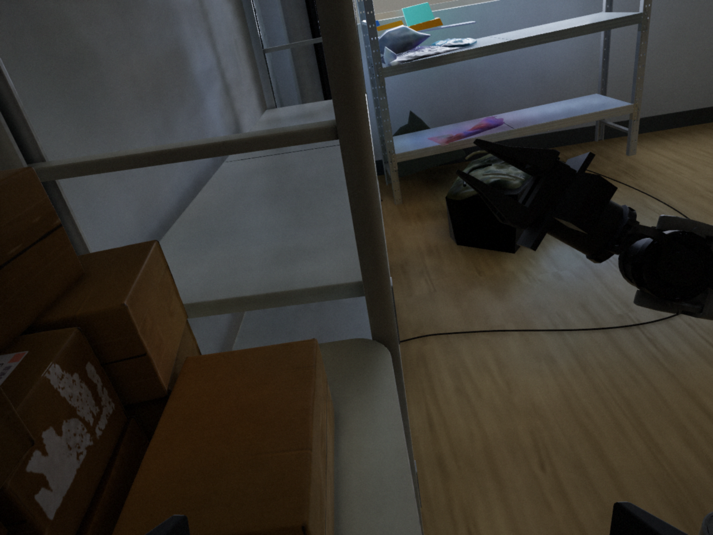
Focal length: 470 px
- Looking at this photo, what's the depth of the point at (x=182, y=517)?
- ~9.8 centimeters.
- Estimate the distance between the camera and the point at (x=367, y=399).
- ~51.6 centimeters.
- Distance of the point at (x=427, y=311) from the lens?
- ~188.8 centimeters.
